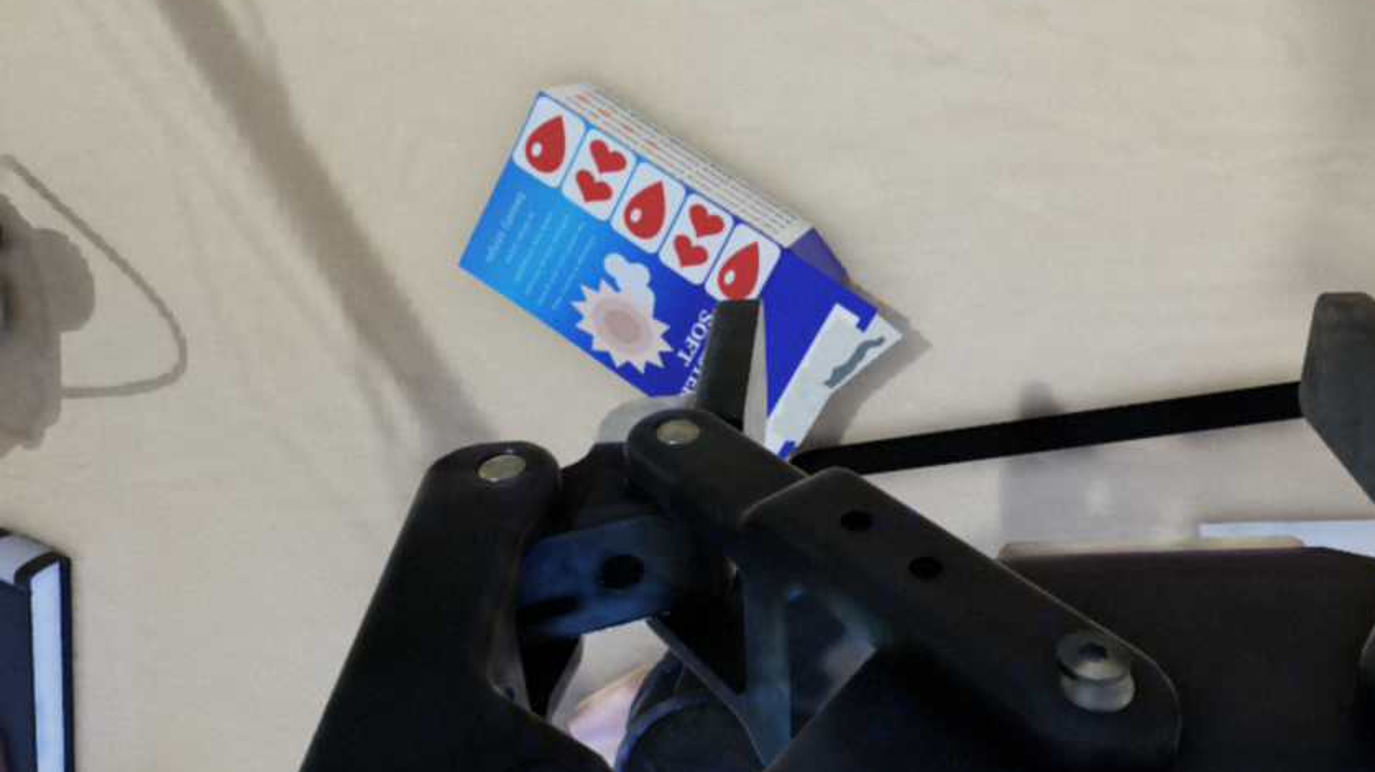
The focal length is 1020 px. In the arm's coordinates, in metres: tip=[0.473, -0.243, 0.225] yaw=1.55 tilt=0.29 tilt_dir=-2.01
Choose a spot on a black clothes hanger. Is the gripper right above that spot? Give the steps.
Black clothes hanger: pixel (901, 449)
Going straight down, the gripper lands at: (1065, 156)
Gap right in the image: about -0.053 m
Gap up in the image: about -0.106 m
Image right, in the arm's axes = (cos(yaw), sin(yaw)) = (cos(1.55), sin(1.55)) = (0.021, 1.000)
Image up, in the arm's axes = (-sin(yaw), cos(yaw)) = (-1.000, 0.021)
Move = gap right * image right + gap up * image up = -0.053 * (0.021, 1.000) + (-0.106) * (-1.000, 0.021) = (0.105, -0.055) m
Goal = tip + move = (0.473, -0.243) + (0.105, -0.055) = (0.578, -0.298) m
Distance to move = sqrt(0.105^2 + (-0.055)^2) = 0.119 m
Lined up (within 0.02 m)? 0.119 >= 0.02, so no
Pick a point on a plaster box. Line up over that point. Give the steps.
Plaster box: pixel (646, 253)
Going straight down, the gripper lands at: (1065, 156)
Gap right in the image: about -0.133 m
Gap up in the image: about -0.032 m
Image right, in the arm's axes = (cos(yaw), sin(yaw)) = (cos(1.55), sin(1.55)) = (0.021, 1.000)
Image up, in the arm's axes = (-sin(yaw), cos(yaw)) = (-1.000, 0.021)
Move = gap right * image right + gap up * image up = -0.133 * (0.021, 1.000) + (-0.032) * (-1.000, 0.021) = (0.029, -0.134) m
Goal = tip + move = (0.473, -0.243) + (0.029, -0.134) = (0.502, -0.377) m
Distance to move = sqrt(0.029^2 + (-0.134)^2) = 0.137 m
Lined up already (within 0.02 m)? 0.137 >= 0.02, so no
